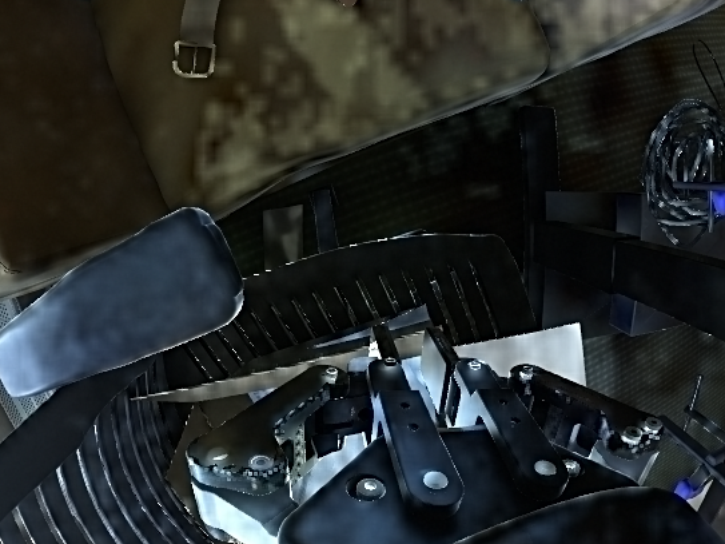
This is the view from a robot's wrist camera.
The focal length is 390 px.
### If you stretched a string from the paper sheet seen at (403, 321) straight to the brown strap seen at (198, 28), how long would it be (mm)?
387

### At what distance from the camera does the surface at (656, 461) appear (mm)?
1106

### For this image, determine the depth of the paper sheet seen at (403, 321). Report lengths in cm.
37.6

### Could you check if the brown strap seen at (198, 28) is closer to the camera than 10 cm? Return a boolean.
false

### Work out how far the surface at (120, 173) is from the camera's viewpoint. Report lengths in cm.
35.6

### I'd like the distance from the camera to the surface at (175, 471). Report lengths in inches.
8.9

